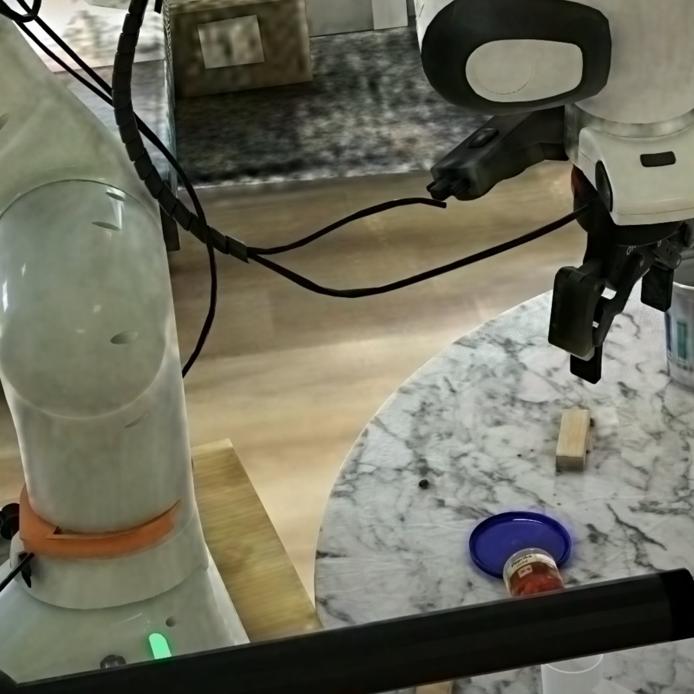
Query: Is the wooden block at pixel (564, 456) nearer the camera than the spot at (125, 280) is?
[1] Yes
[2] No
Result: 2
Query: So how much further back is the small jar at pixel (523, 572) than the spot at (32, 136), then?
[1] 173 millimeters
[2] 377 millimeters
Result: 2
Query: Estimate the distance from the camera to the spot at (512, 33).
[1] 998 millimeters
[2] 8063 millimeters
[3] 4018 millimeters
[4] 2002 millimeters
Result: 1
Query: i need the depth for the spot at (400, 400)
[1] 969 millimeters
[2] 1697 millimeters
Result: 2
